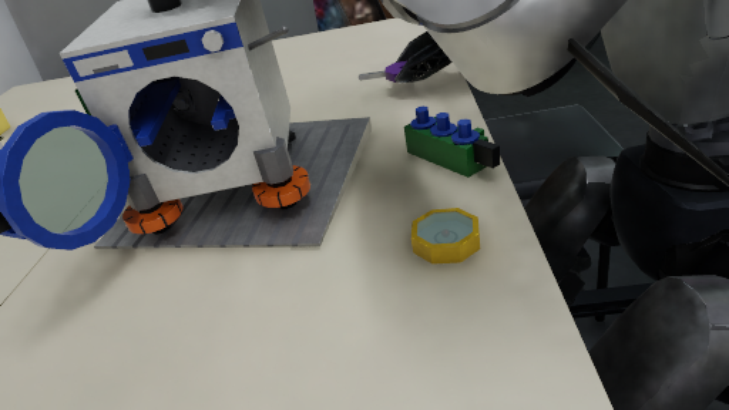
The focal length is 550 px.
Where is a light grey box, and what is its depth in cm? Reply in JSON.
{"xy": [81, 172], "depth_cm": 38.5}
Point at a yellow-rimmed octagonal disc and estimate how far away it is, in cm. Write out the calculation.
Position in the image: (440, 241)
Opposite edges: (411, 237), (479, 234)
Size in pixels = √((479 - 411)² + (237 - 234)²) = 68 px
Physical size ≈ 4.5 cm
Depth = focal length · physical size / size in pixels = 550 · 4.5 / 68 = 36.4 cm
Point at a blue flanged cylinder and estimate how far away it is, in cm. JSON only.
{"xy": [464, 127], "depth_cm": 44.6}
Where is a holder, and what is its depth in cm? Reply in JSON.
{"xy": [442, 155], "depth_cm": 47.2}
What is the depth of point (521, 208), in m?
0.408
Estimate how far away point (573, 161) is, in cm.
63.6
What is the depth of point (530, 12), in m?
0.219
